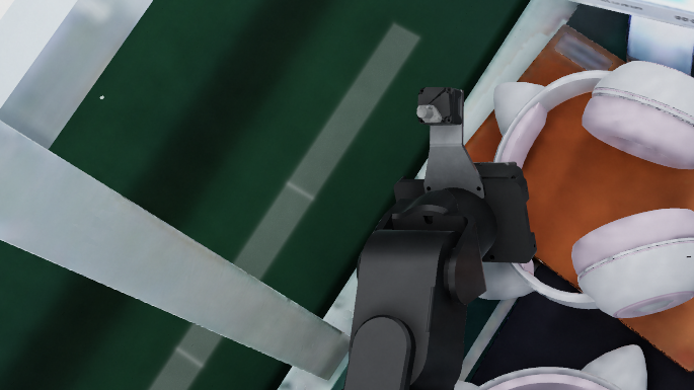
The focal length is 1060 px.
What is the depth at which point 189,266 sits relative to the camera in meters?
0.602

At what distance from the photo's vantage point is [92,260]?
1.703 feet

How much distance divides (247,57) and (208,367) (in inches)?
11.65

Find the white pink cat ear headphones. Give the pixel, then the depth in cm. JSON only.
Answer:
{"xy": [640, 124], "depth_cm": 77.5}

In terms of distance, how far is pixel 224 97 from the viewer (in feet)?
3.351

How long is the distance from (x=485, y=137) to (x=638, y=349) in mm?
227

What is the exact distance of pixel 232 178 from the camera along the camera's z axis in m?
0.995

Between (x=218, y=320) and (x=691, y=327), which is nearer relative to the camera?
(x=218, y=320)

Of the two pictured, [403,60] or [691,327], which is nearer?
[691,327]

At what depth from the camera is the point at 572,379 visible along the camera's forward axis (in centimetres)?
81.4

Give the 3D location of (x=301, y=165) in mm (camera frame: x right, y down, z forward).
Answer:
(-42, -27, 980)

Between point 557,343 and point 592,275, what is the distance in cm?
11.1

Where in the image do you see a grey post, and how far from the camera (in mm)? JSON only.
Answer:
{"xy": [52, 224], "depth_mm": 478}

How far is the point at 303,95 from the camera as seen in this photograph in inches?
39.37

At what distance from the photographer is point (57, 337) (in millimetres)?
995

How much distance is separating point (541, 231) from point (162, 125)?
1.249 feet

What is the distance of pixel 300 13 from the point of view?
3.365 feet

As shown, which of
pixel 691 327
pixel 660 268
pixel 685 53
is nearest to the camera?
pixel 660 268

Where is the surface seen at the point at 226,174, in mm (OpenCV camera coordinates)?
(-112, -19, 998)
